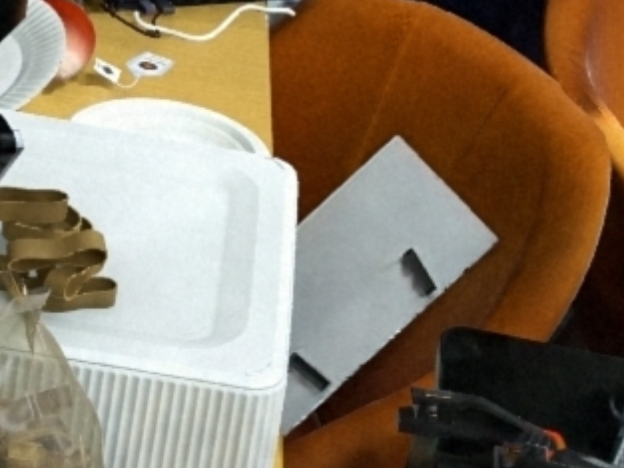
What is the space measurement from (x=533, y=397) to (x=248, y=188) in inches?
10.19

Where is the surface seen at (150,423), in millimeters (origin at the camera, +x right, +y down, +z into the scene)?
(-86, 101, 1004)

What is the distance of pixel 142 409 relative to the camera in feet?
3.280

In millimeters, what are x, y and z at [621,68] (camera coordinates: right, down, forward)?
(365, -196, 2233)

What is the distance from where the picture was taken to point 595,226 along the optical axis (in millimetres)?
1614

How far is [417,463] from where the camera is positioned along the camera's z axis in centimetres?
120.7

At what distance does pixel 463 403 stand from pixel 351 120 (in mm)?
677

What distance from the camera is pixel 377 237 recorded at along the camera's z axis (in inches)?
68.52

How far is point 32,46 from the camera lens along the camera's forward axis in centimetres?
155.0

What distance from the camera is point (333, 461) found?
1418mm

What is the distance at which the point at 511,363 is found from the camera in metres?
1.322

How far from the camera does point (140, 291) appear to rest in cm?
106.4
